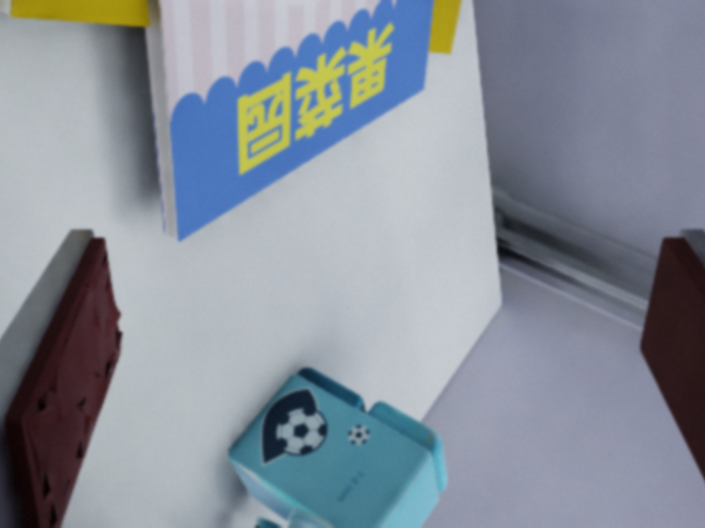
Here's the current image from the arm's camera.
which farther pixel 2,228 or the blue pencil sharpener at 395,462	the blue pencil sharpener at 395,462
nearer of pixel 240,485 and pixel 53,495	pixel 53,495
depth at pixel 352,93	320 mm
